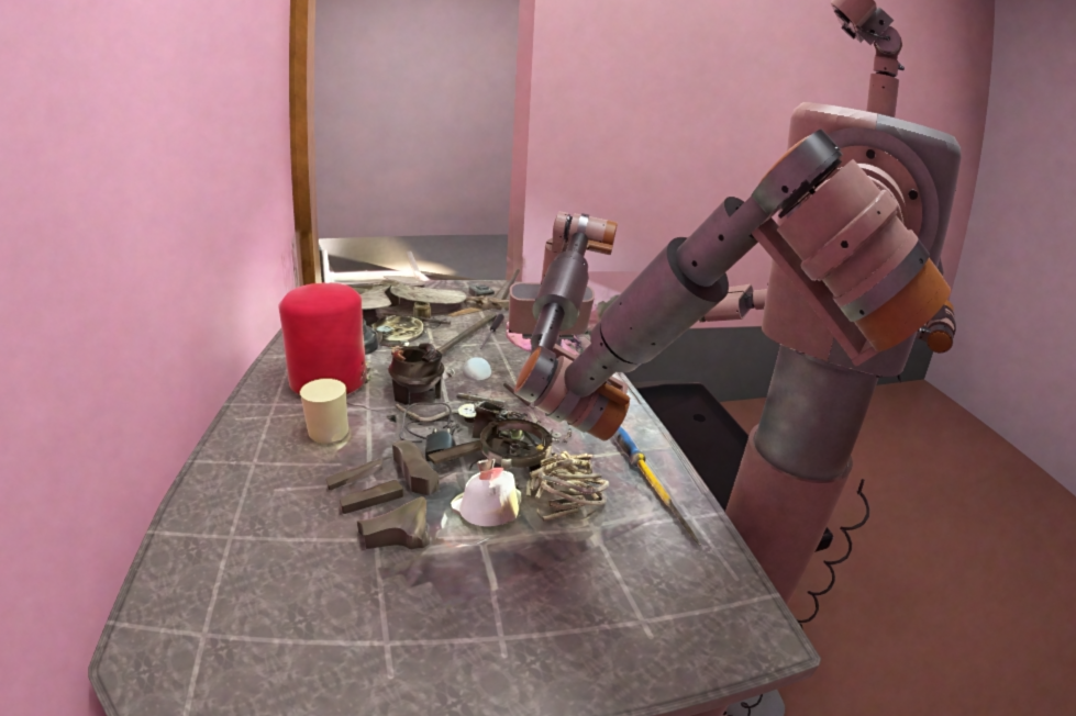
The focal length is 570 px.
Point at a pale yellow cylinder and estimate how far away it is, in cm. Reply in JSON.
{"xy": [324, 400], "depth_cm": 86.3}
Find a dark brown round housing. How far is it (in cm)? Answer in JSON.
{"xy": [491, 448], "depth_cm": 83.8}
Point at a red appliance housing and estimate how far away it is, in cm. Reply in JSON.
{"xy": [308, 317], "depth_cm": 94.6}
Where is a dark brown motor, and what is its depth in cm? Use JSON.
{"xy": [418, 377], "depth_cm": 100.4}
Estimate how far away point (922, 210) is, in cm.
45.0
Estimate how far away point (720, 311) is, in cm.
116.0
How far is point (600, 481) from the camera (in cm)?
80.7
